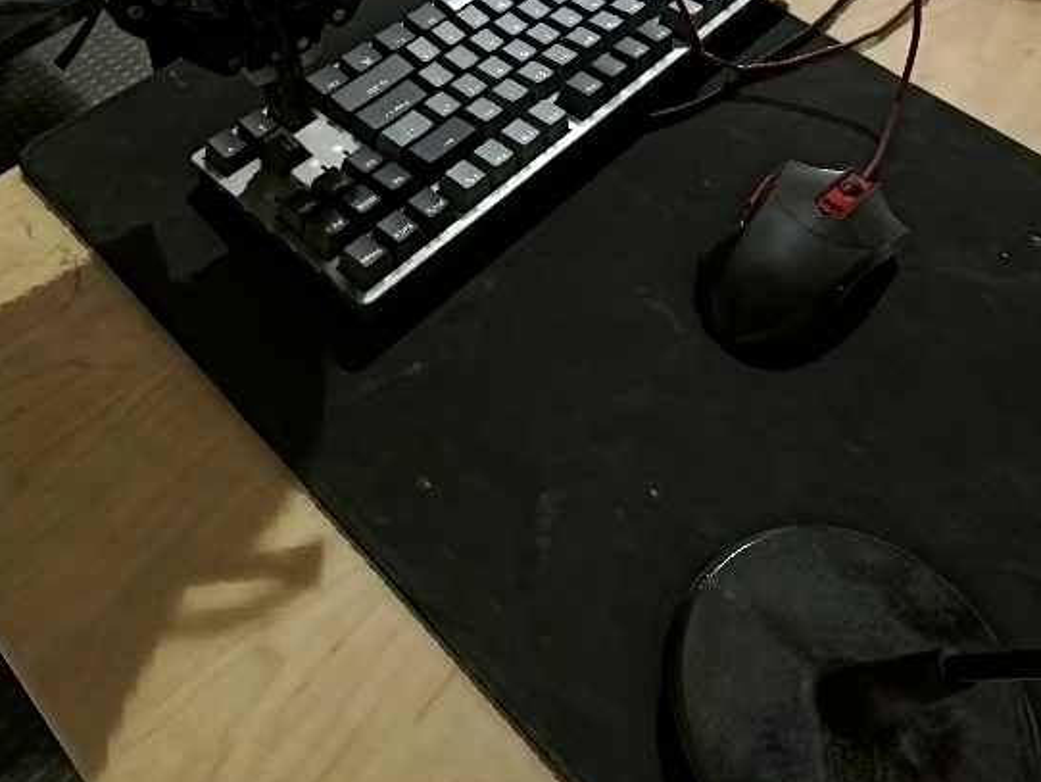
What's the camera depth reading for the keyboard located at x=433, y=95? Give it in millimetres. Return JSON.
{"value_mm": 409}
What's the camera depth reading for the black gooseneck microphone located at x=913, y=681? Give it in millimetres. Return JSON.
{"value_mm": 226}
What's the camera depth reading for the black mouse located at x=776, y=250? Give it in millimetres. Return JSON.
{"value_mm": 350}
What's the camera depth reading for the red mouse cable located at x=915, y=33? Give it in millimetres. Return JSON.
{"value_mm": 411}
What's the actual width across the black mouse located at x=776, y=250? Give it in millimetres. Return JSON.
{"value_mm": 58}
